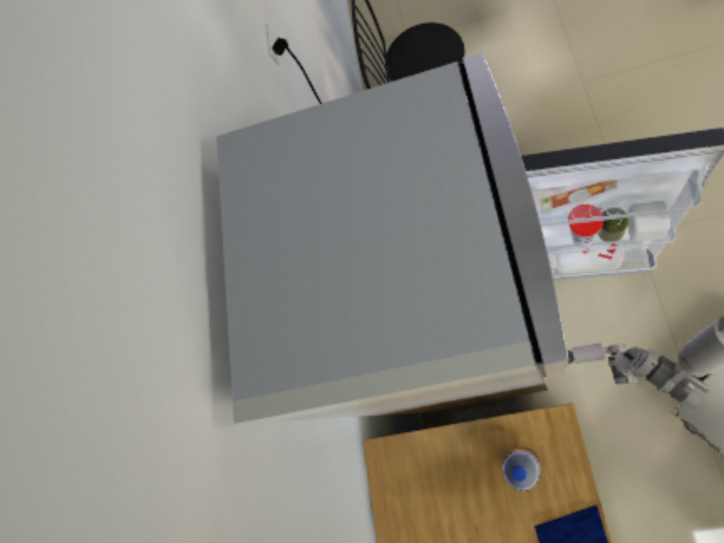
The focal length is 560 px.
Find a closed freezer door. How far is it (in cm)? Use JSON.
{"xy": [535, 287], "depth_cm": 87.4}
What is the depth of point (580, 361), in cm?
159.6
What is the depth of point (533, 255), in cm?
89.0
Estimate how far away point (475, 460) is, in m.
1.550
